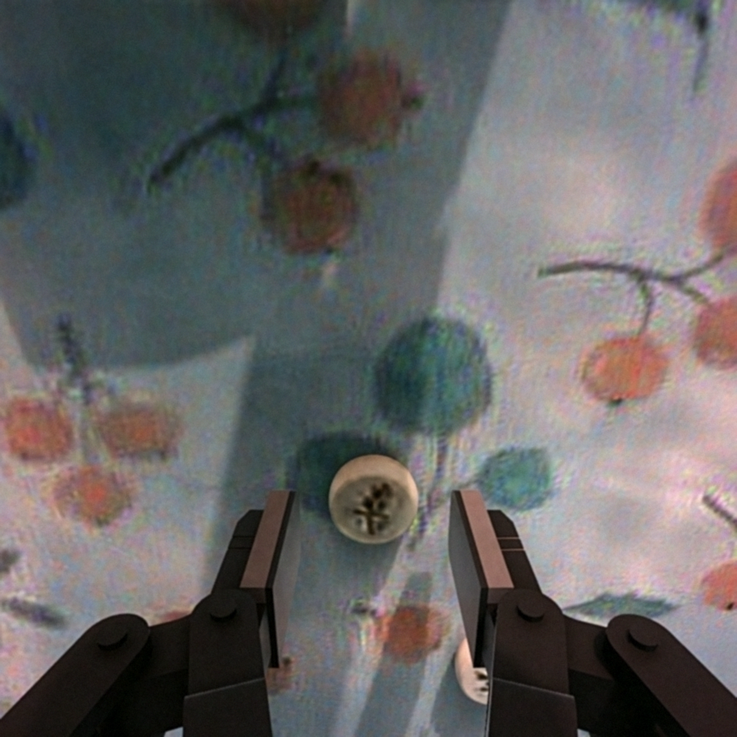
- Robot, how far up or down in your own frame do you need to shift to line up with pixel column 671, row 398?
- Should be 3.0 cm up.
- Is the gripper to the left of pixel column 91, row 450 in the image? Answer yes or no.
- No.
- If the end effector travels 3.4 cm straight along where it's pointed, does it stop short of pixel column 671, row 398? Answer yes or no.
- No.
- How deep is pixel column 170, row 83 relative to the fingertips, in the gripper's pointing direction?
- Something like 1.7 cm.
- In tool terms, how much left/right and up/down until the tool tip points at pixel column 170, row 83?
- Move the gripper 4.5 cm left and 10.5 cm up.
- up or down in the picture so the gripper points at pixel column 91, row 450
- It's up.
